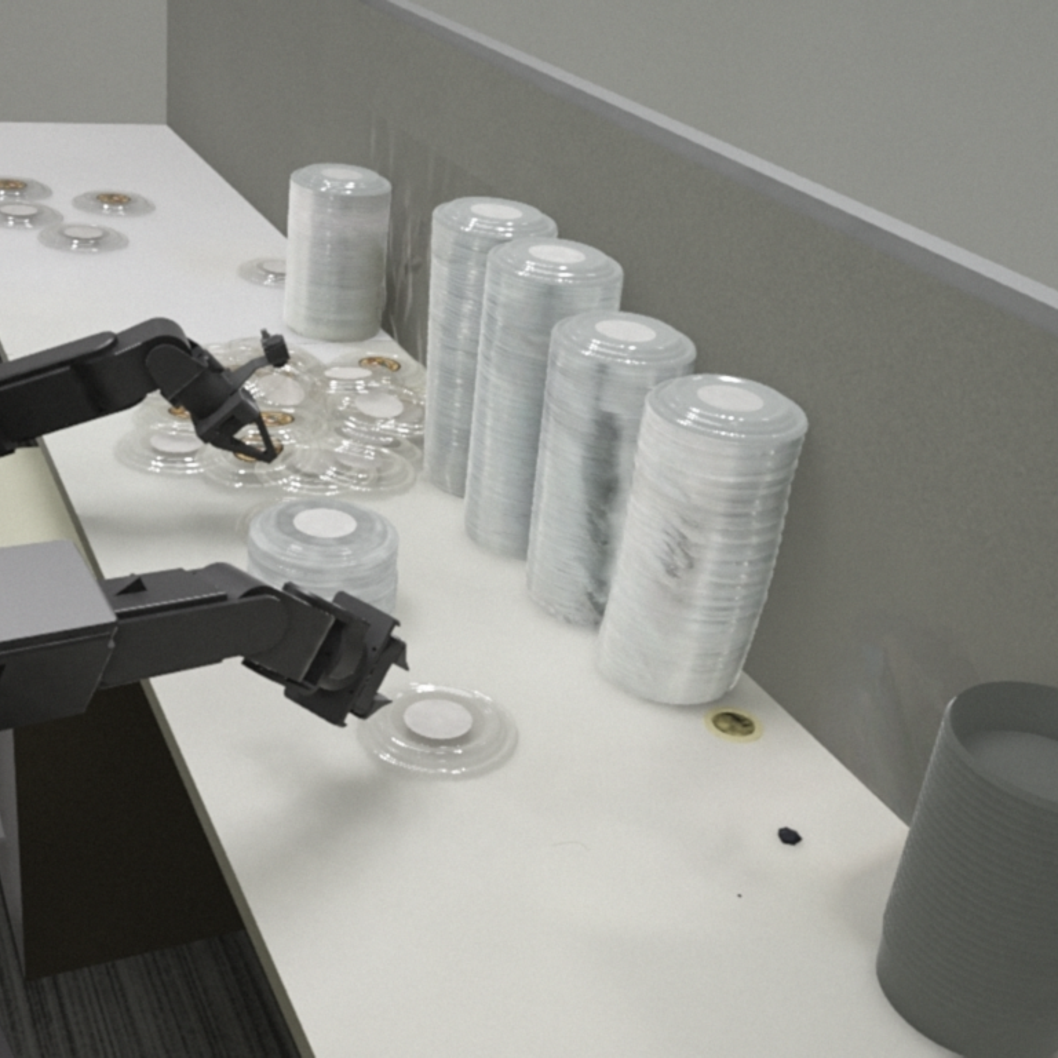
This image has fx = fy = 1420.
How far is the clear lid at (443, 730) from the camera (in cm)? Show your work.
True span ≈ 15.3 cm
Edges: (355, 730), (517, 730)
Apparent span = 517 − 355 = 162 px
Depth = focal length × true span / apparent span = 1420 × 15.3 / 162 = 134.1 cm
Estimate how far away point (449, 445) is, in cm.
178.9
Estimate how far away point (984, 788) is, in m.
0.987
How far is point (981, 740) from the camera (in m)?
1.091
